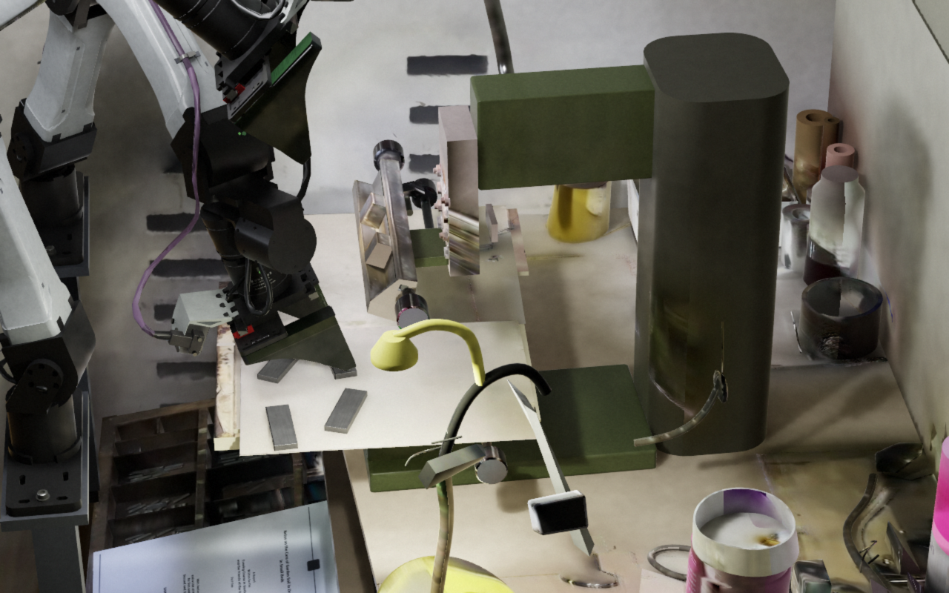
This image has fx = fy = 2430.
Not the length, the width: how wide is the dark tape roll seen at 843,307, in metres?
roughly 0.09 metres
So how far away from us is the long metal fixture in this picture, in metres?
It's about 2.42 metres away.
how far away is the jar from the camera in this shot
Give it in metres.
It's roughly 2.76 metres from the lens.
closest to cam between the dark tape roll seen at 843,307 and the yellow desk lamp seen at 442,567?
The nearer one is the yellow desk lamp.
